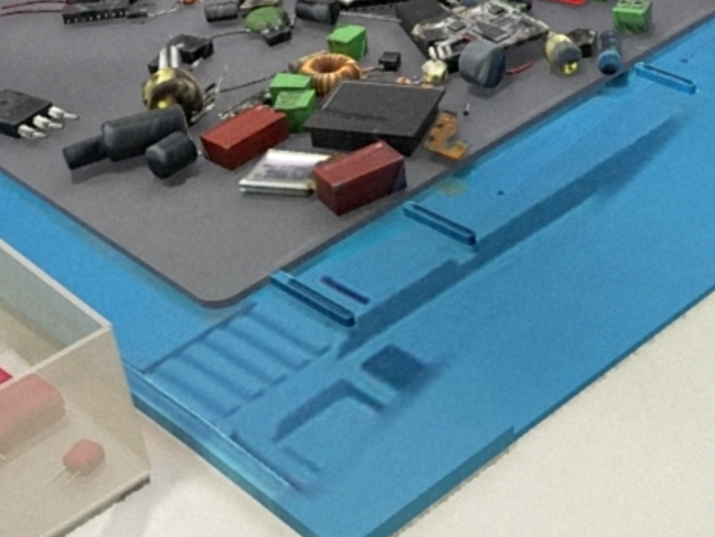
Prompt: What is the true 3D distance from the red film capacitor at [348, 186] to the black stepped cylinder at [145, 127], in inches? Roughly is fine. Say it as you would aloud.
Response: three inches

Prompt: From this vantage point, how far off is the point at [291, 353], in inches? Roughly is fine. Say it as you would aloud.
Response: fourteen inches

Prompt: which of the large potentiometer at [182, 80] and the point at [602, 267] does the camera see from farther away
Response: the large potentiometer at [182, 80]

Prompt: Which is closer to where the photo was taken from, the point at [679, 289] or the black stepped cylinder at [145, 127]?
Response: the point at [679, 289]

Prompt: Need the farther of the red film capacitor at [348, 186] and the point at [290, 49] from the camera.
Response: the point at [290, 49]

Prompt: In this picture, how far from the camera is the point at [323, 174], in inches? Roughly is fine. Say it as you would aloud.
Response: sixteen inches

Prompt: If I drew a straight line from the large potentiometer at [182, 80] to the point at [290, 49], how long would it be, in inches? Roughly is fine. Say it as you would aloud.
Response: two inches

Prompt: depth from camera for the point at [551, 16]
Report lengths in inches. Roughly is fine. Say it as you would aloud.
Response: nineteen inches

